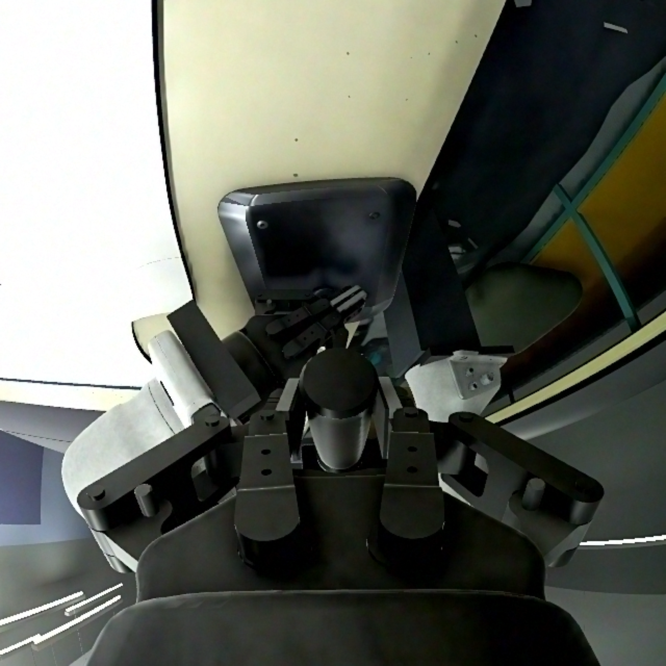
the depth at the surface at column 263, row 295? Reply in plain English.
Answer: The surface at column 263, row 295 appears at a camera distance of 0.323 m.
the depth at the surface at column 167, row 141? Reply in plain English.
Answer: The surface at column 167, row 141 appears at a camera distance of 0.195 m.
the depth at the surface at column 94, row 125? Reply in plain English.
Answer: The surface at column 94, row 125 appears at a camera distance of 0.157 m.
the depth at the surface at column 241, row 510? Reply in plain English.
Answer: The surface at column 241, row 510 appears at a camera distance of 0.055 m.
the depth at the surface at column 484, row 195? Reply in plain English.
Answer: The surface at column 484, row 195 appears at a camera distance of 1.255 m.
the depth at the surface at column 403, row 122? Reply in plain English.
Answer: The surface at column 403, row 122 appears at a camera distance of 0.205 m.
